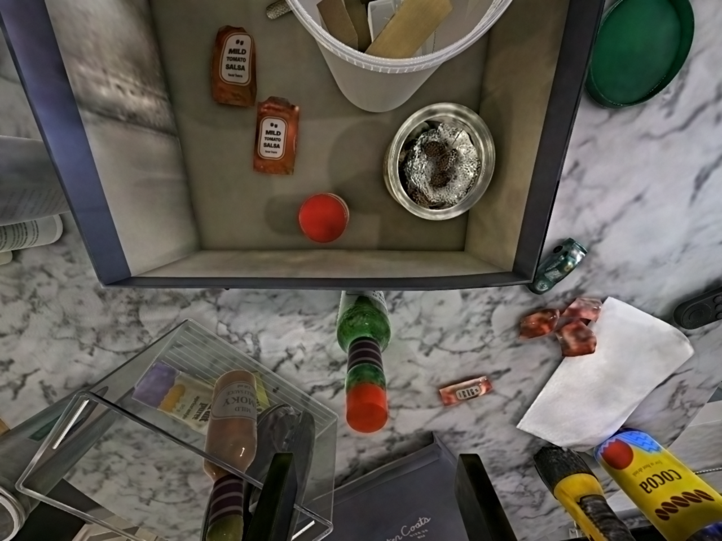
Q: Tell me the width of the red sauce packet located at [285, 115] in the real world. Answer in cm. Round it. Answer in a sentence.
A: The estimated width of the red sauce packet located at [285, 115] is 4 cm.
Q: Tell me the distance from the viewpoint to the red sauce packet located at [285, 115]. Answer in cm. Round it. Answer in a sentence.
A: The distance from the camera to the red sauce packet located at [285, 115] is 24 cm.
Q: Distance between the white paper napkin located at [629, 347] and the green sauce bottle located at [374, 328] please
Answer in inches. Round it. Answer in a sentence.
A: The white paper napkin located at [629, 347] and the green sauce bottle located at [374, 328] sit about 15 in from each other.
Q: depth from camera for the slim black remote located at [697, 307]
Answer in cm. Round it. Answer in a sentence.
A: The z-distance from the camera to the slim black remote located at [697, 307] is 30 cm.
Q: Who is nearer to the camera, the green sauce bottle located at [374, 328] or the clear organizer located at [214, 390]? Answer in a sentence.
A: The green sauce bottle located at [374, 328] and the clear organizer located at [214, 390] differ in depth, and the closer of them is the green sauce bottle.
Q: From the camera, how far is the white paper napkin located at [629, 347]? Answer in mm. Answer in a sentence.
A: From the lens, the white paper napkin located at [629, 347] is about 327 mm away.
